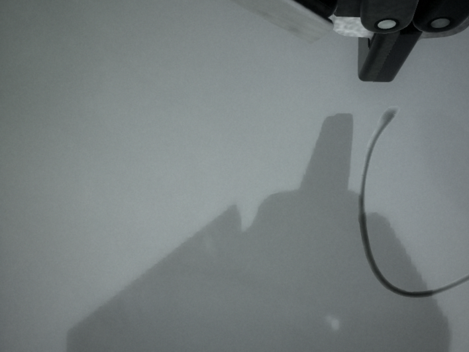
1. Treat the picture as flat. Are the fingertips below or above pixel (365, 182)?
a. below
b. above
b
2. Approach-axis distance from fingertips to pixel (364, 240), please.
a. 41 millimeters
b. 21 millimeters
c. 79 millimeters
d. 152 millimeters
a
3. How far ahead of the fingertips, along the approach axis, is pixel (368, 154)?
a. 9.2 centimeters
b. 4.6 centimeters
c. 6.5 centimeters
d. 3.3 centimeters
d
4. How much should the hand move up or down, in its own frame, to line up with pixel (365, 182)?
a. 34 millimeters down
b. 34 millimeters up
a
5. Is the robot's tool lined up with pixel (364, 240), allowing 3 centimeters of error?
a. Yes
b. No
b
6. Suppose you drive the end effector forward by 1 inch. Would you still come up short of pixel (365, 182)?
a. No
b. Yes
b
